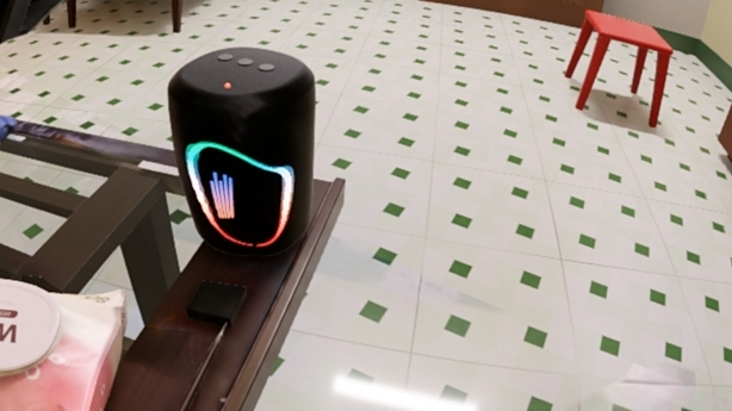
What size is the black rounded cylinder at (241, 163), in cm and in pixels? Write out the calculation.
True size ≈ 15.0 cm
Edges: (241, 46), (241, 255)
Size in pixels = 255 − 46 = 209 px
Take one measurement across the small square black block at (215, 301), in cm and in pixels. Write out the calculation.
True size ≈ 3.3 cm
Edges: (193, 296), (240, 308)
Size in pixels = √((240 − 193)² + (308 − 296)²) = 49 px
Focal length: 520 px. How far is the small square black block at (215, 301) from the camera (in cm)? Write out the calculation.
Depth = focal length × true size / size in pixels = 520 × 3.3 / 49 = 35.0 cm
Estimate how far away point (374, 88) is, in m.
1.633
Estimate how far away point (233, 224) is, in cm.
34.6
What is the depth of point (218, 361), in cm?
30.4
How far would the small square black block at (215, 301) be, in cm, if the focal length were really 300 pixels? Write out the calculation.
Depth = focal length × true size / size in pixels = 300 × 3.3 / 49 = 20.2 cm
